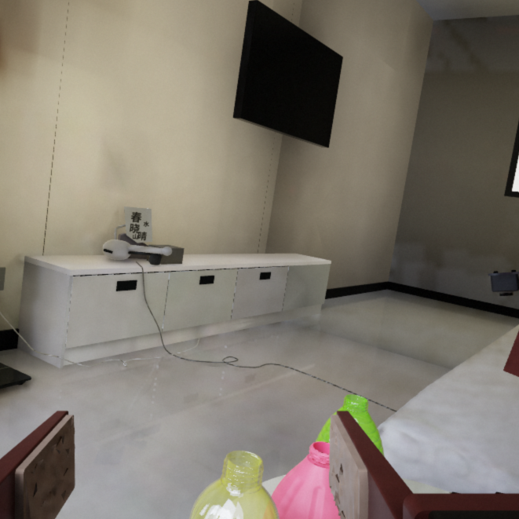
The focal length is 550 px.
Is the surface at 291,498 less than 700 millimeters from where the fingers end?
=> yes
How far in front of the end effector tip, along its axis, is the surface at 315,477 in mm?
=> roughly 274 millimeters
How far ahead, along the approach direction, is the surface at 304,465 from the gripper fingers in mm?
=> roughly 286 millimeters
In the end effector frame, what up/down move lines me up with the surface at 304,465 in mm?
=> down: 129 millimeters
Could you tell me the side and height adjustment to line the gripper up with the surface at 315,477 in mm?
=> right: 73 millimeters, down: 134 millimeters
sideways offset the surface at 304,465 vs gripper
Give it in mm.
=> right: 65 millimeters
